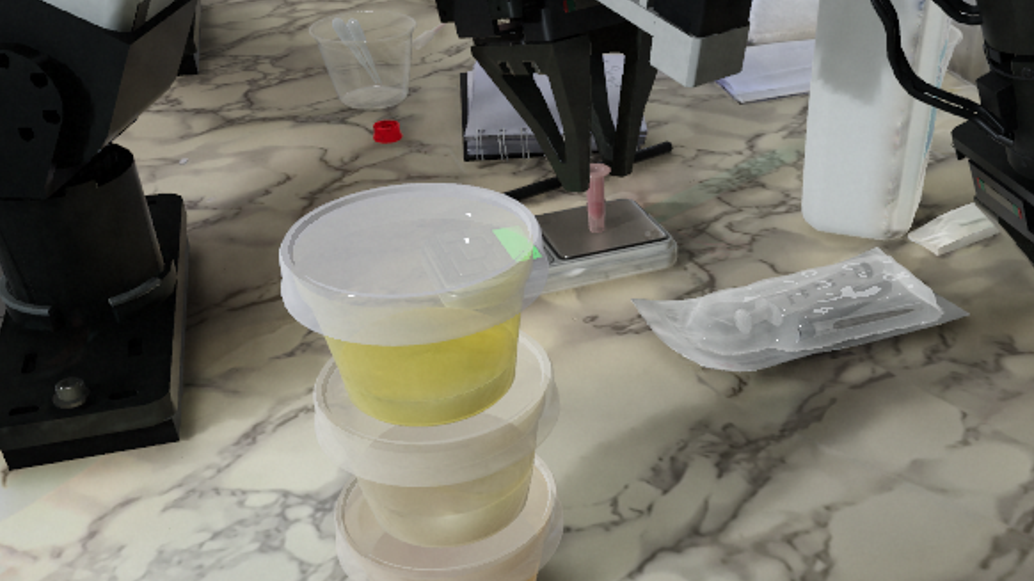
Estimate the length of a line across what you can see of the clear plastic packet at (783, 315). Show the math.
Physical span: about 12.8 cm
Edge pixels: (663, 341), (925, 286)
Span in the image = sqrt((925 - 663)^2 + (341 - 286)^2) = 268 px
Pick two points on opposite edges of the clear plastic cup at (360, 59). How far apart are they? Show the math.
Physical span: about 5.5 cm
Edge pixels: (323, 59), (409, 59)
Span in the image = 409 - 323 = 86 px
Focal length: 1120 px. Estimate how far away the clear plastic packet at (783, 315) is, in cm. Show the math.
Distance = focal length * physical span / span in the image = 1120 * 12.8 / 268 = 53.5 cm
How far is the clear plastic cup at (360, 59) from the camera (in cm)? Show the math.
Distance = focal length * physical span / span in the image = 1120 * 5.5 / 86 = 71.6 cm
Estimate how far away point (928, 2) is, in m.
0.518
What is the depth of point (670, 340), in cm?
49.1
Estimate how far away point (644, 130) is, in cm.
68.0
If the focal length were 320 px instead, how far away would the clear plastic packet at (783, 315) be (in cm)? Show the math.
Distance = focal length * physical span / span in the image = 320 * 12.8 / 268 = 15.3 cm
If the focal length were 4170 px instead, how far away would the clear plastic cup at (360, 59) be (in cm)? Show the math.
Distance = focal length * physical span / span in the image = 4170 * 5.5 / 86 = 266.7 cm
